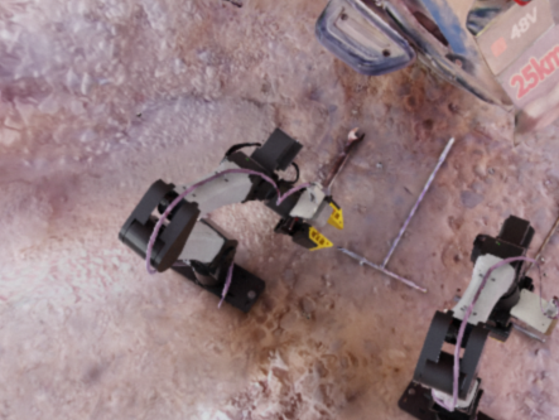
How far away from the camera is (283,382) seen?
3.47 meters

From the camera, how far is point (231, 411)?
344.7 centimetres

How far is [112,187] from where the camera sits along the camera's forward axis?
361.0 cm

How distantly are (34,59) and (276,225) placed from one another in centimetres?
62.9

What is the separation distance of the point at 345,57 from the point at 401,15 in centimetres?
12.4

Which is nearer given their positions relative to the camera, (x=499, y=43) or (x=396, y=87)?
(x=499, y=43)

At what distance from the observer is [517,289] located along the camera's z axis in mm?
3295

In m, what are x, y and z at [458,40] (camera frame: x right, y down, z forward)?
(0.309, -0.292, 3.336)

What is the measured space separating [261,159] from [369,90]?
378 mm

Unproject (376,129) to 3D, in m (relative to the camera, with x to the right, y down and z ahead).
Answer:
(0.183, -0.152, 3.631)

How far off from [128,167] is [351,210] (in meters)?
0.43

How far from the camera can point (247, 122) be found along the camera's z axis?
3.64 meters

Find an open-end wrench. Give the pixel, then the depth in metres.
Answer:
[326,184], 3.590 metres

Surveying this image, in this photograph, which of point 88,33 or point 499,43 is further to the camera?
point 88,33

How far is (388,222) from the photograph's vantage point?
3.56 m

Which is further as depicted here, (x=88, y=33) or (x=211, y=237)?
(x=88, y=33)

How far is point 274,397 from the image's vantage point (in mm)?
3459

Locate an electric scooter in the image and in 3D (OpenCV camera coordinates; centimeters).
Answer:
[490,56], at (35.7, -26.1, 327.8)

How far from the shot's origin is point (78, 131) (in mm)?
3672
